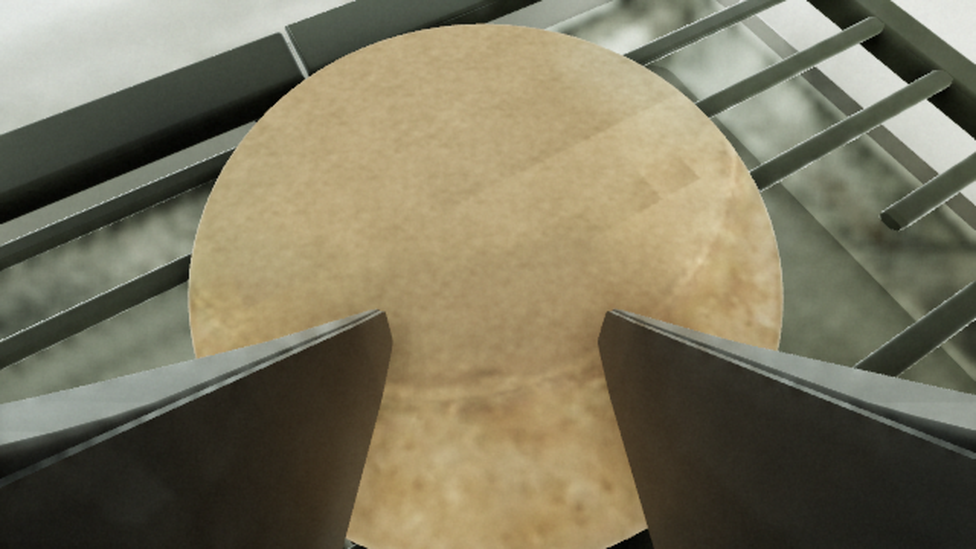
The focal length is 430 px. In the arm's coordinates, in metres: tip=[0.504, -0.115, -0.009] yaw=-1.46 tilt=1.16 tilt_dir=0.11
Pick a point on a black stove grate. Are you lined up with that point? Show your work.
Black stove grate: pixel (870, 25)
Spot straight below the gripper: (493, 348)
Offset right in the image ≈ 0.164 m
Offset up in the image ≈ 0.145 m
Image right, in the arm's axes = (cos(yaw), sin(yaw)) = (cos(-1.46), sin(-1.46)) = (0.111, -0.994)
Image up, in the arm's axes = (-sin(yaw), cos(yaw)) = (0.994, 0.111)
Move = offset right × image right + offset up × image up = 0.164 × (0.111, -0.994) + 0.145 × (0.994, 0.111) = (0.162, -0.147) m
Target = tip + move = (0.504, -0.115) + (0.162, -0.147) = (0.666, -0.262) m
Distance to move = √(0.162² + (-0.147)²) = 0.219 m
Lined up (within 0.02 m)? 0.219 ≥ 0.02, so no
